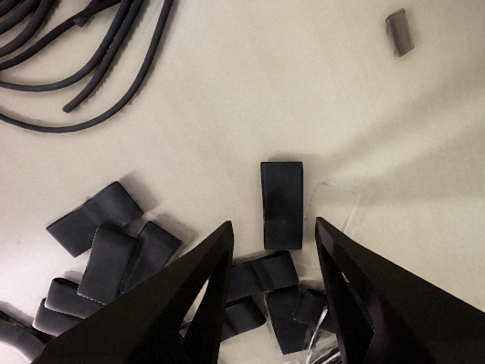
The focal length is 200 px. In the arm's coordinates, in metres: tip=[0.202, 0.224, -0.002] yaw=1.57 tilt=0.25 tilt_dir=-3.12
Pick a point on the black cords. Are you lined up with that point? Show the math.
Black cords: at (36, 46)
Where the gripper would land: (274, 219)
Offset right in the picture ≈ -0.117 m
Offset up in the picture ≈ 0.101 m
Picture right, in the arm's axes = (cos(yaw), sin(yaw)) = (cos(1.57), sin(1.57)) = (0.001, 1.000)
Picture up, in the arm's axes = (-sin(yaw), cos(yaw)) = (-1.000, 0.001)
Move = offset right * picture right + offset up * picture up = -0.117 * (0.001, 1.000) + 0.101 * (-1.000, 0.001) = (-0.101, -0.117) m
Target = tip + move = (0.202, 0.224) + (-0.101, -0.117) = (0.101, 0.107) m
Distance to move = sqrt((-0.101)^2 + (-0.117)^2) = 0.155 m
Lined up (within 0.02 m)? 0.155 >= 0.02, so no
